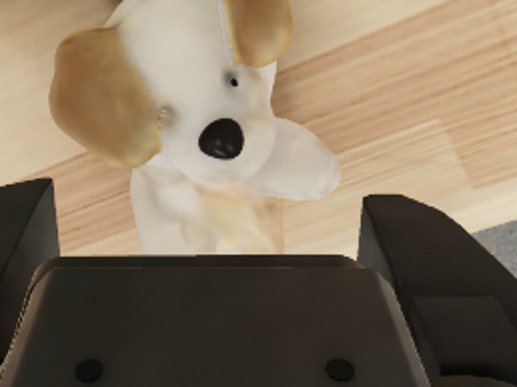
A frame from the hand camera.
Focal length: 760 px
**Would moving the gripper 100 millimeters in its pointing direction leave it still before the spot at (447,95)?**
No.

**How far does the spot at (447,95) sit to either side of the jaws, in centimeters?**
5.5 centimeters to the right.

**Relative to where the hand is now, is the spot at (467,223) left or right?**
Right.

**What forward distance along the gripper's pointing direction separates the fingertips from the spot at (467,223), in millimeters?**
64 millimeters.

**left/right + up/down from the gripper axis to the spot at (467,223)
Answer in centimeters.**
7.0 centimeters to the right / 3.3 centimeters down.

